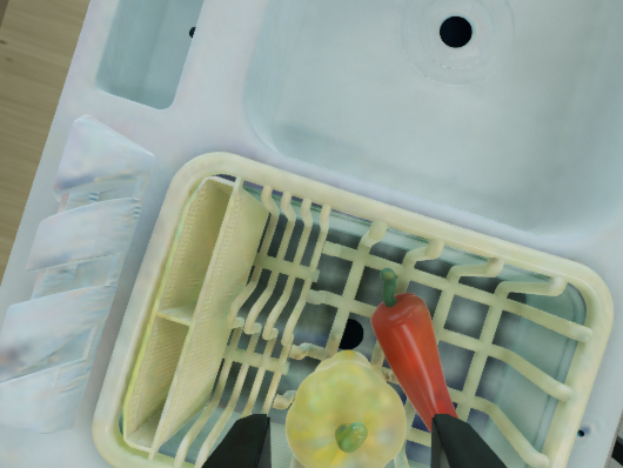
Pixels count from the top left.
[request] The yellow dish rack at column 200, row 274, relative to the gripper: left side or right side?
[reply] Left, as far as I can tell.
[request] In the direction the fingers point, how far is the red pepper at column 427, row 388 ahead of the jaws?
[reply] The red pepper at column 427, row 388 is 5.2 centimeters ahead.
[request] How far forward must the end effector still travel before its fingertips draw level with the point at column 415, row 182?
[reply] 9.9 centimeters.
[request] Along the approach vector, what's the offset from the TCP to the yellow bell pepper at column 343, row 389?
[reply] The yellow bell pepper at column 343, row 389 is 1.8 centimeters ahead.
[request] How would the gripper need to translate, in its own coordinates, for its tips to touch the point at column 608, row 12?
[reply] Travel 13.9 centimeters right, 18.0 centimeters up and 10.9 centimeters forward.
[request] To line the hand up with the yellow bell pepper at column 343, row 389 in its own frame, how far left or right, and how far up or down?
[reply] The in-plane displacement from the gripper axis to the yellow bell pepper at column 343, row 389 amounts to 0.2 centimeters left and 1.1 centimeters up.
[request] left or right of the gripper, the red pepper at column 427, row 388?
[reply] Should be right.
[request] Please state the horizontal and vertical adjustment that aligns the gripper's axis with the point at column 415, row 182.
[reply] Just 3.6 centimeters right and 9.0 centimeters up.
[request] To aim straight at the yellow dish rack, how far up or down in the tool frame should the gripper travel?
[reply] 4.8 centimeters up in the tool frame.
